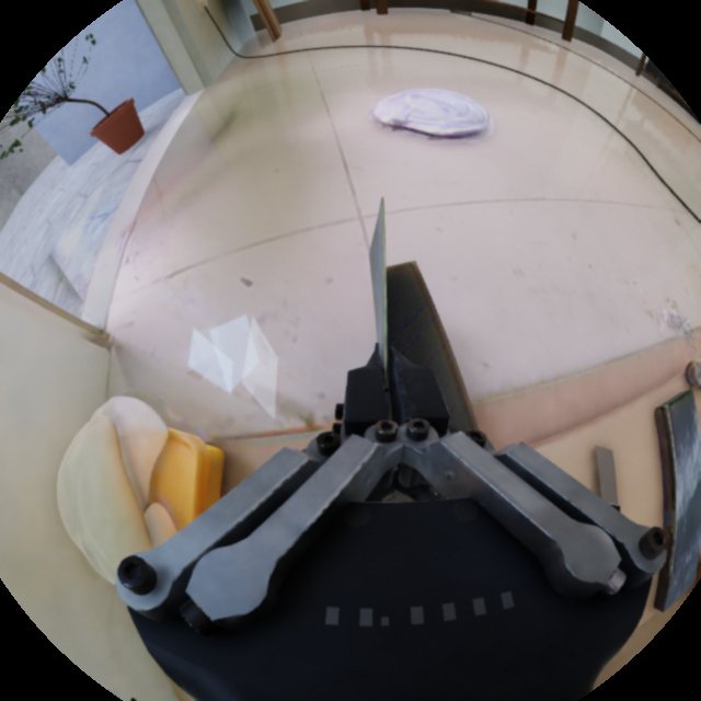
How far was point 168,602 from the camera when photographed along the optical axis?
0.02 meters

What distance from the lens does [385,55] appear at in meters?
0.49

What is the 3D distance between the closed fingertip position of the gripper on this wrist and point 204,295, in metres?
0.23

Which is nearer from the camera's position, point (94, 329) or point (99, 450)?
point (99, 450)

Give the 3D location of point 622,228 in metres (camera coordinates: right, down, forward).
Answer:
(0.370, -0.166, 0.240)

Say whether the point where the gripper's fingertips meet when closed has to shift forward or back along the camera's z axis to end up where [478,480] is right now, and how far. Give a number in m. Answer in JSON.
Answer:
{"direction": "back", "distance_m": 0.090}

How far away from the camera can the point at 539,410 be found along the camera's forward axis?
189 millimetres

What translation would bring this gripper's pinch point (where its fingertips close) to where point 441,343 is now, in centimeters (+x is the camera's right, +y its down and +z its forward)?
(3.8, -0.3, 2.8)

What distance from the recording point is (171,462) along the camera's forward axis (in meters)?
0.17

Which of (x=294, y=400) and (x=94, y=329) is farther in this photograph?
(x=94, y=329)

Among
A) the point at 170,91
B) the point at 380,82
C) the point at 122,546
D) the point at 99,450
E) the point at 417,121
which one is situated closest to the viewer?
the point at 122,546

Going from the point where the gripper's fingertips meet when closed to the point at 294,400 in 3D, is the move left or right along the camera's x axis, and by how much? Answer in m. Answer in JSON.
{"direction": "left", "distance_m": 0.061}

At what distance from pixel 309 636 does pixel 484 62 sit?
3.303 ft

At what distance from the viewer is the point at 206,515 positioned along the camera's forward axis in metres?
0.04

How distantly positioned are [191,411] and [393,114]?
46.1cm

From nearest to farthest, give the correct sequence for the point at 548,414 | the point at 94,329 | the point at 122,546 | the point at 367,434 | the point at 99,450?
1. the point at 367,434
2. the point at 122,546
3. the point at 99,450
4. the point at 548,414
5. the point at 94,329

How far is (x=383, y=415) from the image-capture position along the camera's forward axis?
73 millimetres

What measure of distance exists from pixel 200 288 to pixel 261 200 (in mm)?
134

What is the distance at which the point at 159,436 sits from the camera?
16.8 centimetres

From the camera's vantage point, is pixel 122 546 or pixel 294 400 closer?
pixel 122 546

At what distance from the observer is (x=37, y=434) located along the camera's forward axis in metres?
0.15

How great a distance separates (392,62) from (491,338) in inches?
29.47

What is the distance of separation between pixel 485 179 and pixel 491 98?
1.028 ft

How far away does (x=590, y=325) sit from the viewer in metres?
0.21

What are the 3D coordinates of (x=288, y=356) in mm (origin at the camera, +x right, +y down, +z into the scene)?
(-53, 5, 245)

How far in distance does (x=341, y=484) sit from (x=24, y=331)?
0.34m

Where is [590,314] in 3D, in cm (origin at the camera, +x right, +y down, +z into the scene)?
(24.0, -3.6, 21.6)
